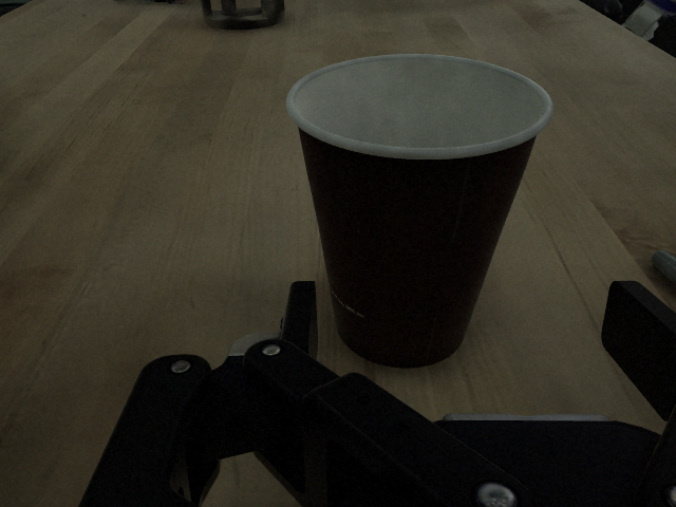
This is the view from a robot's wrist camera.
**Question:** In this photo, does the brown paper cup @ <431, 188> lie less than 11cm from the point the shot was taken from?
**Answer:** Nope

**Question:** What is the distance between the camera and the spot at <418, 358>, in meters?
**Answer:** 0.220m

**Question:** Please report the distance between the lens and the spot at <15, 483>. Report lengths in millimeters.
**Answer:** 187mm

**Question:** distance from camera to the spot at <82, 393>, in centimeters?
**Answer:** 21.7cm

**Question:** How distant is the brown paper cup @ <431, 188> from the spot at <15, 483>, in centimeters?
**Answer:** 17.5cm

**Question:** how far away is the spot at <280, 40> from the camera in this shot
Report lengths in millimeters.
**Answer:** 621mm

